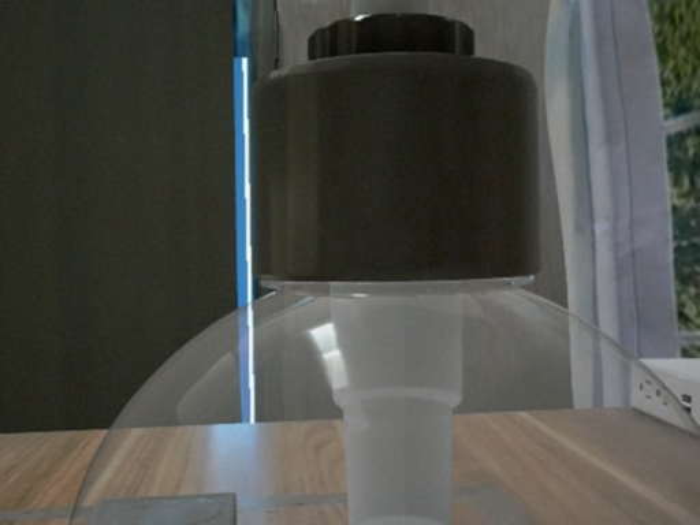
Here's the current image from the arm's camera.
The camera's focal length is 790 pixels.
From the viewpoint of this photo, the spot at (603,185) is 2.8 feet away.
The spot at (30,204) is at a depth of 5.8 feet.
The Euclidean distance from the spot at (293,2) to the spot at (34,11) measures 1.9 feet.
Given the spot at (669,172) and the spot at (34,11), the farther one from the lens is the spot at (34,11).
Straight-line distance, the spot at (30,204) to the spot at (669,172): 4.7 feet.
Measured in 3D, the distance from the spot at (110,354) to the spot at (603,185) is 4.3 feet.
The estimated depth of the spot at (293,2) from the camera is 6.2 feet.
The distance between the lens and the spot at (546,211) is 6.5 feet.
